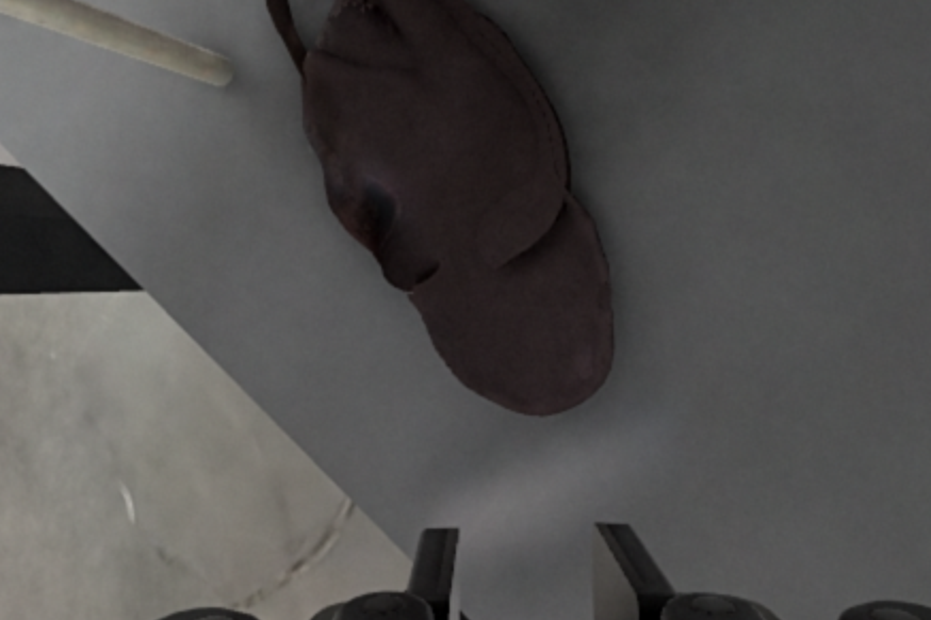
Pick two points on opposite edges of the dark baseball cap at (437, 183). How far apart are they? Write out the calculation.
Actual size ~ 15.1 cm
Edges: (336, 218), (566, 140)
Size in pixels = sqrt((566 - 336)**2 + (218 - 140)**2) = 243 px
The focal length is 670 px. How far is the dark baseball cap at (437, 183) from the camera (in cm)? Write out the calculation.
Depth = focal length * actual size / size in pixels = 670 * 15.1 / 243 = 41.6 cm
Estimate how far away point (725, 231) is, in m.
0.357
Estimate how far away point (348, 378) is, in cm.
43.0
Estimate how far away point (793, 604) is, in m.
0.337
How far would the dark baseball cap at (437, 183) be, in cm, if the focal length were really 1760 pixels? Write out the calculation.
Depth = focal length * actual size / size in pixels = 1760 * 15.1 / 243 = 109.4 cm
